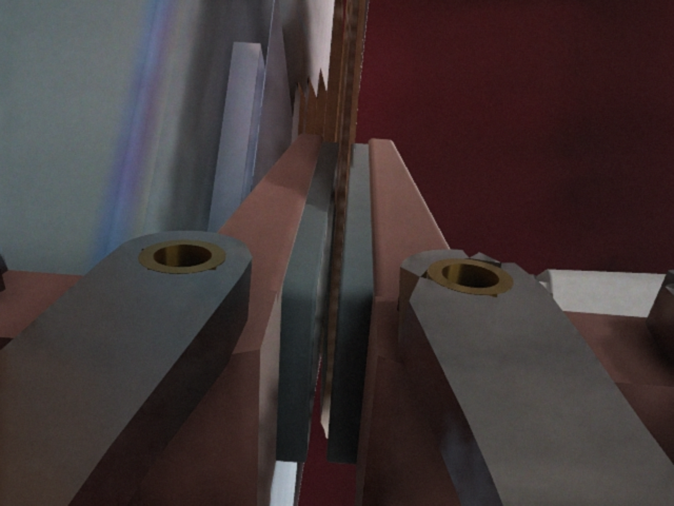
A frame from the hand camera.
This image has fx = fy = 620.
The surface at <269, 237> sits 61 millimeters from the camera.
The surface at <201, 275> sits 40 millimeters from the camera.
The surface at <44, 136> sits 85 millimeters from the camera.
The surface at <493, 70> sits 741 millimeters from the camera.
